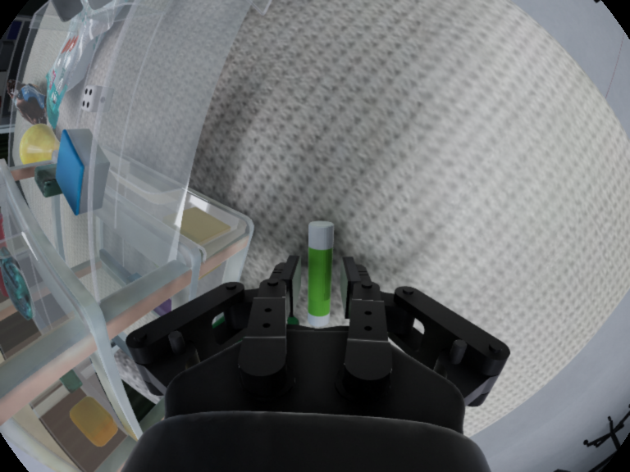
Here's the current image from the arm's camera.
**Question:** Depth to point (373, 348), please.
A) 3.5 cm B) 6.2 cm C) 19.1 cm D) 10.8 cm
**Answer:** B

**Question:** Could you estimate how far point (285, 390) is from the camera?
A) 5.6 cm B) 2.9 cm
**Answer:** A

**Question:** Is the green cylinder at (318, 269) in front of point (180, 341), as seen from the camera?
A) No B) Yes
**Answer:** A

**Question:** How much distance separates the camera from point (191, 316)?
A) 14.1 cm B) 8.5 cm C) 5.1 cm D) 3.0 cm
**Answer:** B

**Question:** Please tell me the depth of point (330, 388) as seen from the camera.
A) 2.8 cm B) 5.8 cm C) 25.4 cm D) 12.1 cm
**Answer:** B

